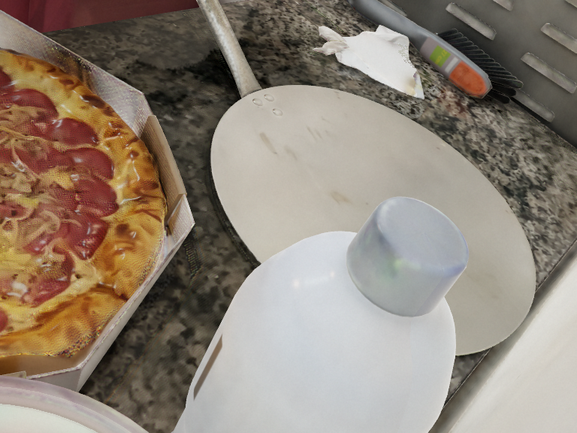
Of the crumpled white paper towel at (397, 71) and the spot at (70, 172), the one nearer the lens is the spot at (70, 172).
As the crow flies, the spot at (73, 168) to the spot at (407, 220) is 35.1 cm.
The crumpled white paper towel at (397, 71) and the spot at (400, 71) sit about 0.5 cm from each other.
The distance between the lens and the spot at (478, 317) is 54.4 cm.
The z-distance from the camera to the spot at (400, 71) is 81.2 cm.
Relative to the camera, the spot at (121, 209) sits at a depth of 46.2 cm.
